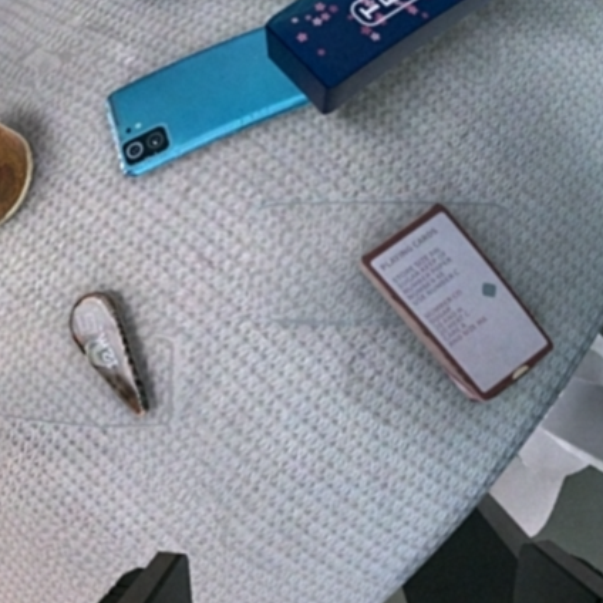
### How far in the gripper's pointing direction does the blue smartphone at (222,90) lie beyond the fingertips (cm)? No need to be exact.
That'd be 15 cm.

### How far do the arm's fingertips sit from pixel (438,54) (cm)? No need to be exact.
32 cm, roughly.

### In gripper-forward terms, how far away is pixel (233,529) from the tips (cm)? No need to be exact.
Roughly 19 cm.

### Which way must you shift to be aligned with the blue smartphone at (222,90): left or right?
Left, that's it.

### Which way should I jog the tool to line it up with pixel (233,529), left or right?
Left, judging by the image.

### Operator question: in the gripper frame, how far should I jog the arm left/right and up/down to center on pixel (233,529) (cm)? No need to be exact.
Go 6 cm left and 6 cm down.

